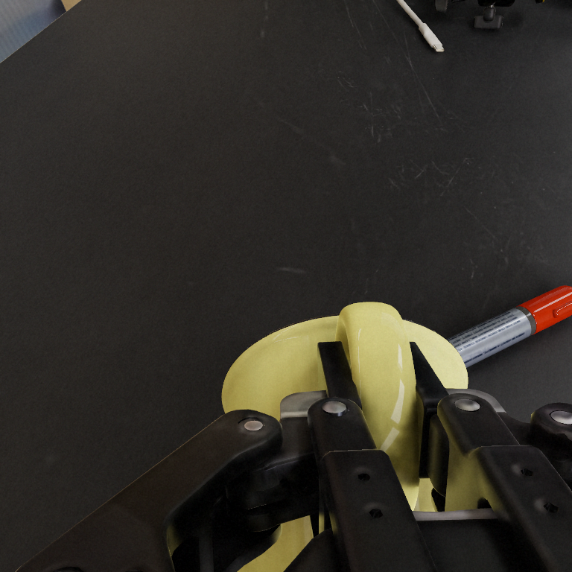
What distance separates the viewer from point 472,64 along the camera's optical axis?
1.554ft

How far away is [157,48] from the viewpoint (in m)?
0.48

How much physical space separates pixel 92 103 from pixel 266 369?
0.33 meters

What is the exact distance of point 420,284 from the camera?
13.63 inches

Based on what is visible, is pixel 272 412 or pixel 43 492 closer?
pixel 272 412

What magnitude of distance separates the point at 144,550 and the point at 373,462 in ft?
0.13

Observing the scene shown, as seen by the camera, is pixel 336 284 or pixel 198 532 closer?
pixel 198 532

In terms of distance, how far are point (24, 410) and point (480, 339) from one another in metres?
0.24

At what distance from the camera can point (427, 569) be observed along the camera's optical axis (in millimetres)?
75

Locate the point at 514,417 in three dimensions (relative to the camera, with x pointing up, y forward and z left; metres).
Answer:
(-0.068, 0.298, -0.118)

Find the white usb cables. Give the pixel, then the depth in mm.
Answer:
[424,28], 491 mm

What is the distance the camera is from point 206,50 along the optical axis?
48.1 cm

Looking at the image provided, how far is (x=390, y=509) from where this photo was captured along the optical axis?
0.09 meters

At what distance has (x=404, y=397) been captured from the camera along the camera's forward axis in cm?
13.8

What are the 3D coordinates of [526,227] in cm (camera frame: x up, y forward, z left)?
(3.8, 37.3, -15.6)

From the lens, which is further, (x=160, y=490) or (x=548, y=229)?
(x=548, y=229)

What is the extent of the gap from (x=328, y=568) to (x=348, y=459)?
20mm

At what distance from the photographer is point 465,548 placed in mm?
87
